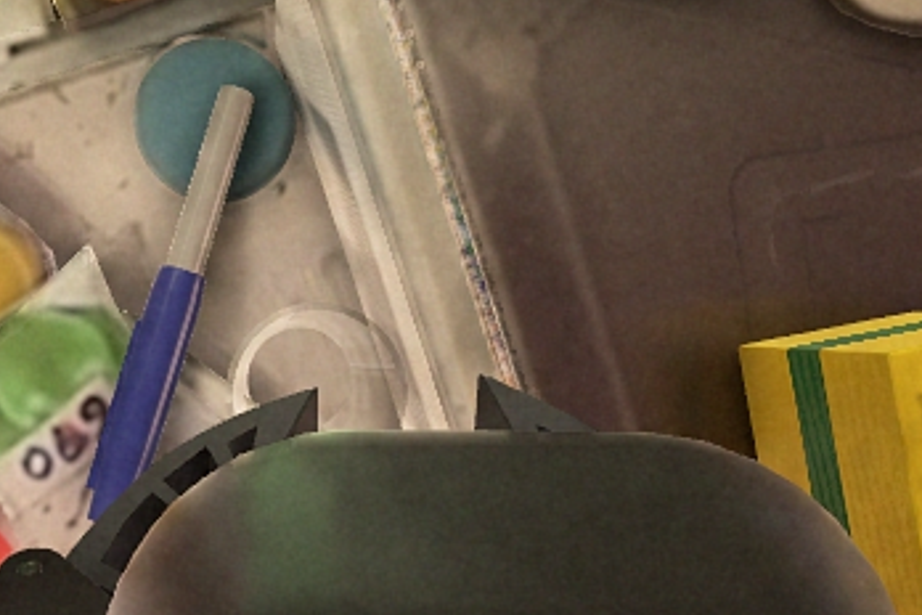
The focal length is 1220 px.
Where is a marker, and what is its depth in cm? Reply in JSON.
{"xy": [223, 144], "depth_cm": 34.2}
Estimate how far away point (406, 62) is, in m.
0.252
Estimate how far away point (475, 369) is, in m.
0.285
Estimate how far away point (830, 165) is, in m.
0.261
